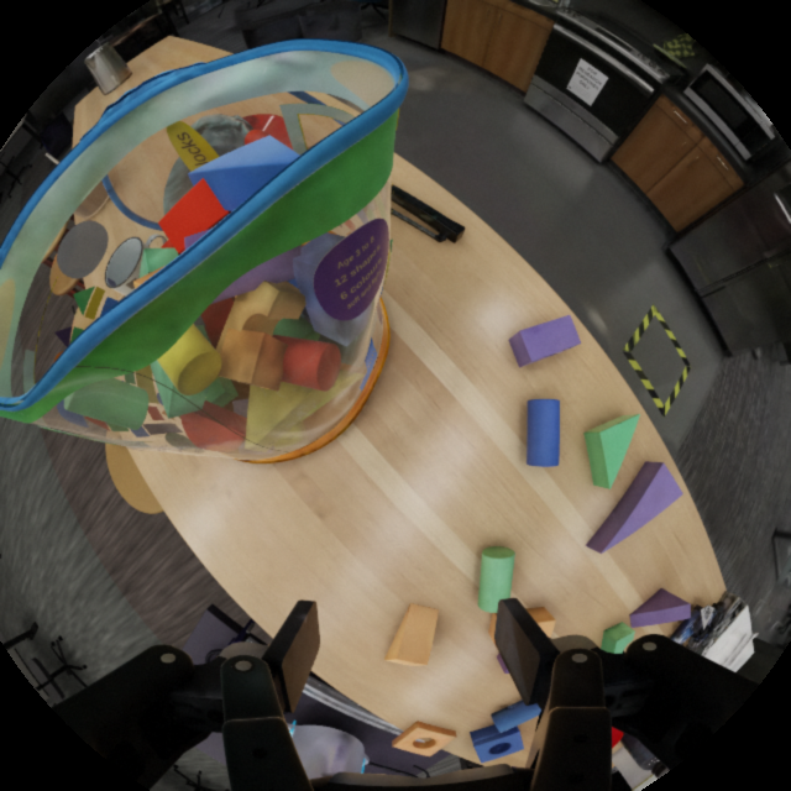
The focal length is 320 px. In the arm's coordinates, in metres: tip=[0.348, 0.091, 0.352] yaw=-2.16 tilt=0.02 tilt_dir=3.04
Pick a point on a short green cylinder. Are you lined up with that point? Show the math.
Short green cylinder: at (491, 571)
Spot straight below the gripper: (396, 491)
Error right in the picture: about 0.105 m
Error up in the picture: about -0.090 m
Picture right, in the arm's axes = (cos(yaw), sin(yaw)) = (cos(-2.16), sin(-2.16)) = (-0.556, -0.831)
Picture up, in the arm's axes = (-sin(yaw), cos(yaw)) = (0.831, -0.556)
Move = error right * picture right + error up * picture up = 0.105 * (-0.556, -0.831) + (-0.090) * (0.831, -0.556) = (-0.133, -0.037) m
Target = tip + move = (0.348, 0.091) + (-0.133, -0.037) = (0.215, 0.054) m
Length of the move = sqrt((-0.133)^2 + (-0.037)^2) = 0.138 m
Lined up (within 0.02 m)? 0.138 >= 0.02, so no
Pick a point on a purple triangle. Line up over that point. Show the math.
Purple triangle: at (660, 494)
Spot straight below the gripper: (396, 491)
Error right in the picture: about 0.354 m
Error up in the picture: about -0.028 m
Picture right, in the arm's axes = (cos(yaw), sin(yaw)) = (cos(-2.16), sin(-2.16)) = (-0.556, -0.831)
Picture up, in the arm's axes = (-sin(yaw), cos(yaw)) = (0.831, -0.556)
Move = error right * picture right + error up * picture up = 0.354 * (-0.556, -0.831) + (-0.028) * (0.831, -0.556) = (-0.220, -0.279) m
Target = tip + move = (0.348, 0.091) + (-0.220, -0.279) = (0.128, -0.188) m
Length of the move = sqrt((-0.220)^2 + (-0.279)^2) = 0.355 m
Already lined up (within 0.02 m)? 0.355 >= 0.02, so no
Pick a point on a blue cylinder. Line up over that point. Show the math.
Blue cylinder: at (540, 454)
Spot straight below the gripper: (396, 491)
Error right in the picture: about 0.156 m
Error up in the picture: about 0.042 m
Picture right, in the arm's axes = (cos(yaw), sin(yaw)) = (cos(-2.16), sin(-2.16)) = (-0.556, -0.831)
Picture up, in the arm's axes = (-sin(yaw), cos(yaw)) = (0.831, -0.556)
Move = error right * picture right + error up * picture up = 0.156 * (-0.556, -0.831) + 0.042 * (0.831, -0.556) = (-0.052, -0.153) m
Target = tip + move = (0.348, 0.091) + (-0.052, -0.153) = (0.296, -0.062) m
Length of the move = sqrt((-0.052)^2 + (-0.153)^2) = 0.162 m
Already lined up (within 0.02 m)? 0.162 >= 0.02, so no
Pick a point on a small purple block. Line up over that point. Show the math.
Small purple block: at (522, 344)
Spot straight below the gripper: (396, 491)
Error right in the picture: about 0.140 m
Error up in the picture: about 0.165 m
Picture right, in the arm's axes = (cos(yaw), sin(yaw)) = (cos(-2.16), sin(-2.16)) = (-0.556, -0.831)
Picture up, in the arm's axes = (-sin(yaw), cos(yaw)) = (0.831, -0.556)
Move = error right * picture right + error up * picture up = 0.140 * (-0.556, -0.831) + 0.165 * (0.831, -0.556) = (0.059, -0.208) m
Target = tip + move = (0.348, 0.091) + (0.059, -0.208) = (0.407, -0.117) m
Length of the move = sqrt(0.059^2 + (-0.208)^2) = 0.216 m
Already lined up (within 0.02 m)? 0.216 >= 0.02, so no
